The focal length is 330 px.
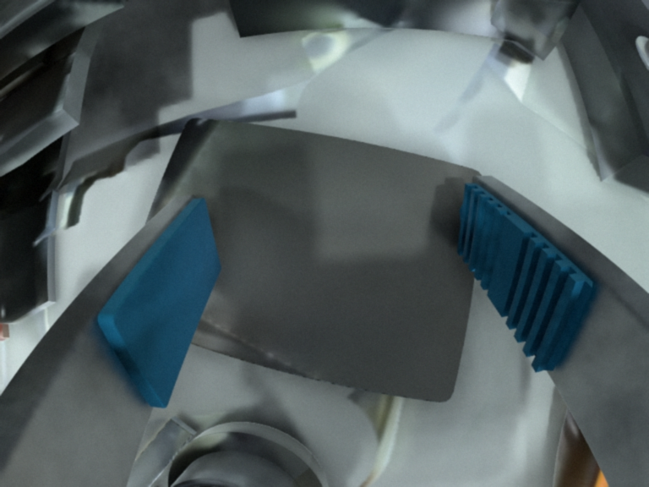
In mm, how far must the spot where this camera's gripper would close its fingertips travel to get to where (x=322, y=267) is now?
13

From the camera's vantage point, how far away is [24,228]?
9.9cm

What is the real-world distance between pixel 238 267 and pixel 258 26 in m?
0.10

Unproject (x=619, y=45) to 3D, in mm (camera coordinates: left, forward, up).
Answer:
(-139, 88, 93)

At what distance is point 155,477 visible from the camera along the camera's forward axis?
3.04 inches

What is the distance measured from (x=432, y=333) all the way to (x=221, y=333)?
5.6 centimetres

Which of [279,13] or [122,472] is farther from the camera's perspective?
[279,13]

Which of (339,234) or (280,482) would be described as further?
(339,234)

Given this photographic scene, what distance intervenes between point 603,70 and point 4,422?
20.0 centimetres

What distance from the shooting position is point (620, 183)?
0.322ft

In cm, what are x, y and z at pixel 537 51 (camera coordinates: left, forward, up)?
(-9.5, 10.7, 8.6)

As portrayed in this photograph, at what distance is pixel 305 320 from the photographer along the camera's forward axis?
0.08 m

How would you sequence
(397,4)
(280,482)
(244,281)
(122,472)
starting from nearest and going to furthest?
(122,472)
(280,482)
(244,281)
(397,4)

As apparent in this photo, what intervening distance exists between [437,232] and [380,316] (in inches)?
1.12

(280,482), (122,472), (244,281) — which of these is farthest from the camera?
(244,281)

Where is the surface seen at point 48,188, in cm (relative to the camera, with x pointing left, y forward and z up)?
(11.8, 10.3, 2.4)

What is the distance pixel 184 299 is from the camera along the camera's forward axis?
6.2 cm

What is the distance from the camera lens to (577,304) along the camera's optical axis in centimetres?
3.9

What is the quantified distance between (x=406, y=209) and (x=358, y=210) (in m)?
0.01

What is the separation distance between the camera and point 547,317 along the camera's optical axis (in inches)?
1.81

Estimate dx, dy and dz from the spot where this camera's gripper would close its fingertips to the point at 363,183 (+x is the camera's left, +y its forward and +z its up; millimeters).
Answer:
(-8, 10, 13)

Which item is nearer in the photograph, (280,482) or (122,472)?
(122,472)

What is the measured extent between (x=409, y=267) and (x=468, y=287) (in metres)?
0.02

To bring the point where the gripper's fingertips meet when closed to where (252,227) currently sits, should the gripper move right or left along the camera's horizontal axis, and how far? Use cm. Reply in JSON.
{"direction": "left", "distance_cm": 2.4}

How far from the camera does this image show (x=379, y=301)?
0.08m

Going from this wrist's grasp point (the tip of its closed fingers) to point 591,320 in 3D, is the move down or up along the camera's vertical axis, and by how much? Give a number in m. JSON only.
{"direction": "down", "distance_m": 0.016}

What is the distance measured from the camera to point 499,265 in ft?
0.20
